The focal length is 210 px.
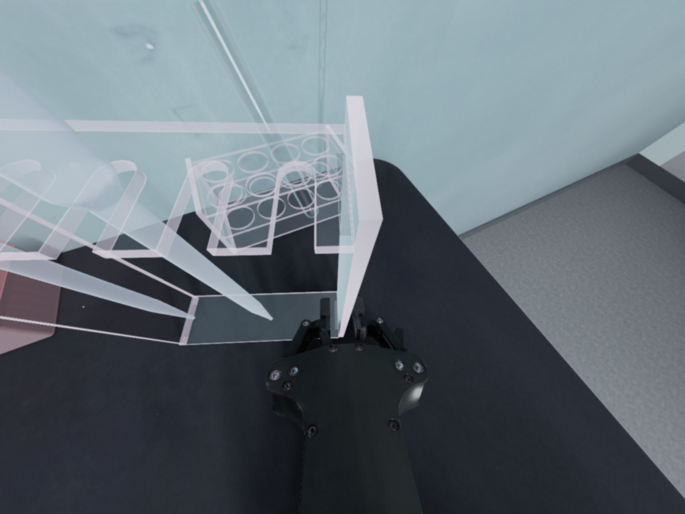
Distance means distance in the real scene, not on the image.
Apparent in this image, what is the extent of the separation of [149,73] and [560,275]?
160.0 cm

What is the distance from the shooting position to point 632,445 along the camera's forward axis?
0.588ft

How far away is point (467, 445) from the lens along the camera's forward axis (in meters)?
0.174

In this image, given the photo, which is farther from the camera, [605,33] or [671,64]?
[671,64]

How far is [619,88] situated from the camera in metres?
0.518

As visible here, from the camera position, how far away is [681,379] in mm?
885

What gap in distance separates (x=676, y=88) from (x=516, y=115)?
87.8 centimetres

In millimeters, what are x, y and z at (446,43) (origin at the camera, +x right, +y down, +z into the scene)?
(117, -242, 236)

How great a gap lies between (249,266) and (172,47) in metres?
0.185

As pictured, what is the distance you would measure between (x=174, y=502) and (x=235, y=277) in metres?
0.176

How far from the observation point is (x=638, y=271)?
111.6 cm

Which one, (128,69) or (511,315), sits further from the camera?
(511,315)

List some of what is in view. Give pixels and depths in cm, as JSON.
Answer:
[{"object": "thin glass rod", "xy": [322, 4], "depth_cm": 15.9}, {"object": "translucent tube", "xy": [95, 288], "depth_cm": 10.7}]

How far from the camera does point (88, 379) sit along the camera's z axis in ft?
0.603

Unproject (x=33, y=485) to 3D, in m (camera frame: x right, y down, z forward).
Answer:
(-0.227, 0.168, 0.153)

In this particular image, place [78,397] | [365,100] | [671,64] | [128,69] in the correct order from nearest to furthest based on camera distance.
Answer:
1. [128,69]
2. [78,397]
3. [365,100]
4. [671,64]

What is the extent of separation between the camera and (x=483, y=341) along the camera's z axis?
21.3 centimetres

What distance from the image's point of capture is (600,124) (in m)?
0.667
